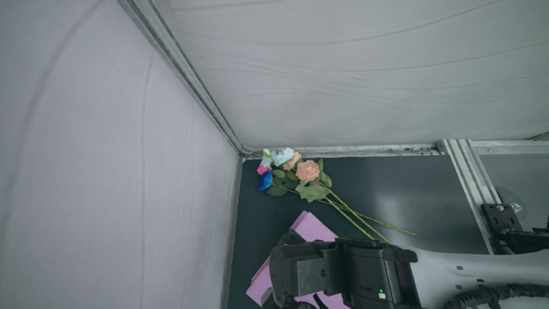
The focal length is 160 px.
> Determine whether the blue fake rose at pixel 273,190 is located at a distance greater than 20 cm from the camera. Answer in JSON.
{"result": true}
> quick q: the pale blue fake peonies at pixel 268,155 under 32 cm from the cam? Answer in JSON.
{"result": false}
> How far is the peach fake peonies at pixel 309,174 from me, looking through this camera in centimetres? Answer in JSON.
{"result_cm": 46.7}
